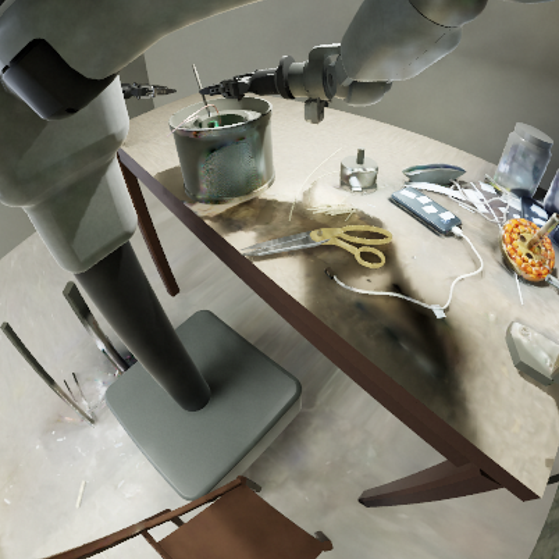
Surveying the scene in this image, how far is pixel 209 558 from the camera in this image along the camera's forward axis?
0.587m

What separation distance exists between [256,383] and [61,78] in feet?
3.425

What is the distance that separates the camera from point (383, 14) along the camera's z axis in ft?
0.670

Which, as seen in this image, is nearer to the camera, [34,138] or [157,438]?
[34,138]

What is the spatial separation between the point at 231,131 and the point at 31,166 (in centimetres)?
32.9

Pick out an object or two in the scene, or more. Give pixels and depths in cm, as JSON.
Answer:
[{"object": "big dusty jar", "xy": [511, 170], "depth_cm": 56.1}, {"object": "grey curved shell", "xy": [413, 173], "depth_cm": 59.0}, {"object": "brown chair", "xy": [203, 551], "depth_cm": 60.0}, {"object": "copper wound stator", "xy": [524, 253], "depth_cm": 43.5}, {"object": "dark grey bar", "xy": [73, 291], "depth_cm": 82.9}]

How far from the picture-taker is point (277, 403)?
1.009 metres

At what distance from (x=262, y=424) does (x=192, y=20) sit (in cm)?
103.9

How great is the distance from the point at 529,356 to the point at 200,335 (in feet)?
3.620

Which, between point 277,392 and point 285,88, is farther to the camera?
point 277,392

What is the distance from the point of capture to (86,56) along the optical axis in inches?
5.58

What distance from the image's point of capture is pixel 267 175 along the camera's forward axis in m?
0.609

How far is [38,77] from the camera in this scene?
0.479ft

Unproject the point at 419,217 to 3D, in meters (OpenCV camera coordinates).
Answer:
(0.261, -0.116, 0.538)

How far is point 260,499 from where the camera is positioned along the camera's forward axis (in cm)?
70.4

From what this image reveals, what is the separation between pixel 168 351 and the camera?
72.4 centimetres

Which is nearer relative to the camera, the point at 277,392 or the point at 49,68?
the point at 49,68

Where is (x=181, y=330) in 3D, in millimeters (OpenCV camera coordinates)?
(-400, 207, 1225)
